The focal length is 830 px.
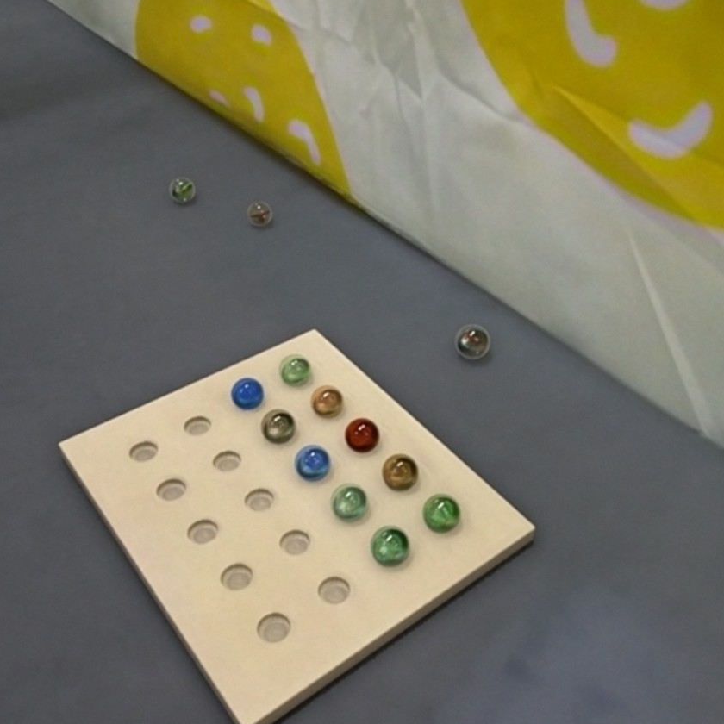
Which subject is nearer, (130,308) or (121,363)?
(121,363)

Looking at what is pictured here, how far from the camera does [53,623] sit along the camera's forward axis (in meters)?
0.286

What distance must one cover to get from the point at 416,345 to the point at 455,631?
0.152 m

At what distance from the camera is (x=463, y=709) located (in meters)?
0.264

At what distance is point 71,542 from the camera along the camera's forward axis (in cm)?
31.1

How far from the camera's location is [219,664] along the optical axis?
0.267m

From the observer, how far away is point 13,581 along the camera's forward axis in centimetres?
29.9

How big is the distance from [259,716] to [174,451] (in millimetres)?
117

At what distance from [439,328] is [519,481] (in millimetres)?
101

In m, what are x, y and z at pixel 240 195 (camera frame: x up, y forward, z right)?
(0.101, 0.503, -0.073)

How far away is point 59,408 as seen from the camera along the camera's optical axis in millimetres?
364

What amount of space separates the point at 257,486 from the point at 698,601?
6.55 inches

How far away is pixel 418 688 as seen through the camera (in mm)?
269

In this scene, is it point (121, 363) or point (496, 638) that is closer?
point (496, 638)

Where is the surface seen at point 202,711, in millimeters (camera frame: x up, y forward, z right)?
(-109, 264, -50)

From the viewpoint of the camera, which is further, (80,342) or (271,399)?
(80,342)

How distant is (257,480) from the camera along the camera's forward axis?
0.325m
